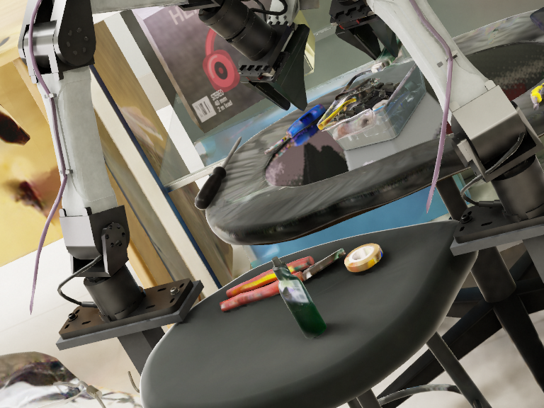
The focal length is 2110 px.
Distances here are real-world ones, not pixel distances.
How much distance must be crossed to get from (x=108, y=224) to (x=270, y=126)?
439mm

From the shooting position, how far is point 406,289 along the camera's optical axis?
8.493 ft

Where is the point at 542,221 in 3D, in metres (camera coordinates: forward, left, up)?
(2.518, -0.323, -0.021)

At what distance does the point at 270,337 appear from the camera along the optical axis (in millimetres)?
2657

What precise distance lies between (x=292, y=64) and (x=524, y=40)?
1.092 ft

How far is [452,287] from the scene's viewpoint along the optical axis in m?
2.601

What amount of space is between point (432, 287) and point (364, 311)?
91 mm

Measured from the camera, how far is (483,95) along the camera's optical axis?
2.514 metres

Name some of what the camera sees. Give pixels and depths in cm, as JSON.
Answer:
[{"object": "beige tape roll", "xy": [363, 255], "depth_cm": 272.0}, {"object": "black handled screwdriver", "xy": [203, 200], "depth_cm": 300.0}, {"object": "clear plastic container", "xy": [360, 125], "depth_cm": 287.4}]

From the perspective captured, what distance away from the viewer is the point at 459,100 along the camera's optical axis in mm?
2519

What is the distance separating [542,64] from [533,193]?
418mm

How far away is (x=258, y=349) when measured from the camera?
264.2 centimetres

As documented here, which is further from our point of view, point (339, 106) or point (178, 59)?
point (178, 59)

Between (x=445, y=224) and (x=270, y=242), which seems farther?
(x=270, y=242)

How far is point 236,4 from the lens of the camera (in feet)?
9.805

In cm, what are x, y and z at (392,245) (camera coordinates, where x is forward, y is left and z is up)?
(271.8, -15.6, -5.3)

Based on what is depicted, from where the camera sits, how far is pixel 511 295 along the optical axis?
3.059 meters

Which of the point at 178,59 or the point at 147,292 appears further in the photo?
the point at 178,59
